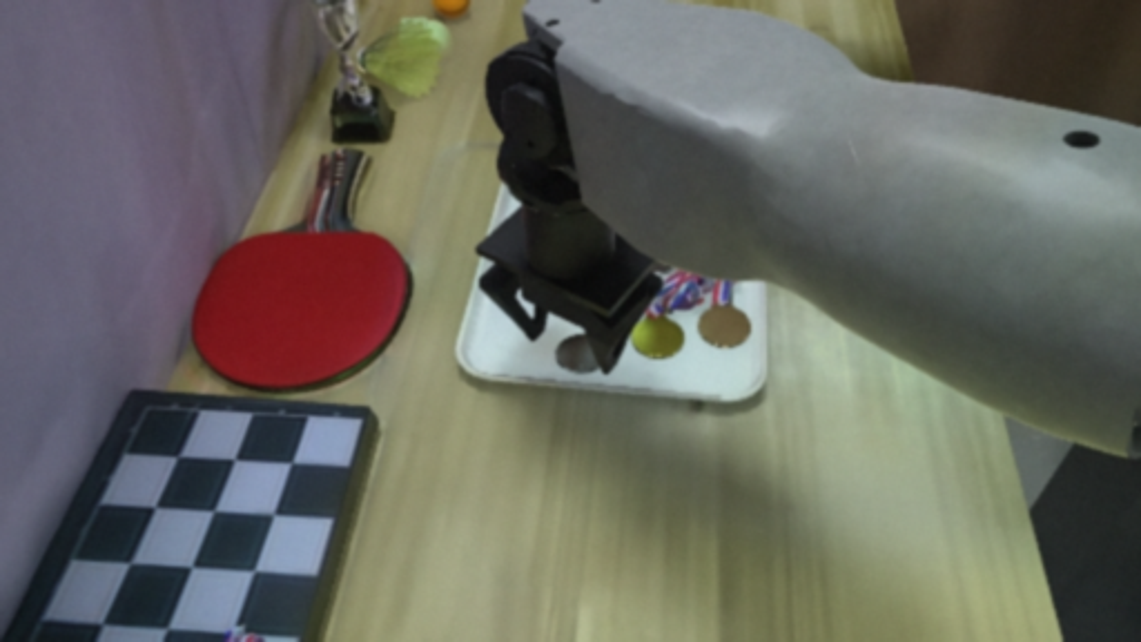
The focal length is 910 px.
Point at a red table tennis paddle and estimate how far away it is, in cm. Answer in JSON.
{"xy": [284, 326], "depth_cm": 68.7}
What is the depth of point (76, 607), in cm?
51.1
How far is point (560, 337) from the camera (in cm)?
68.2
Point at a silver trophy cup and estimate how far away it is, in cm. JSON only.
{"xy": [366, 121], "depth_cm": 84.5}
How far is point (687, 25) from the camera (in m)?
0.413
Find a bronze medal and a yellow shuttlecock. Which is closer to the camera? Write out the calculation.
Bronze medal: at (720, 324), depth ≈ 68.1 cm
Yellow shuttlecock: at (402, 63), depth ≈ 93.4 cm
Compare the depths: 68.1 < 93.4
Closer: bronze medal
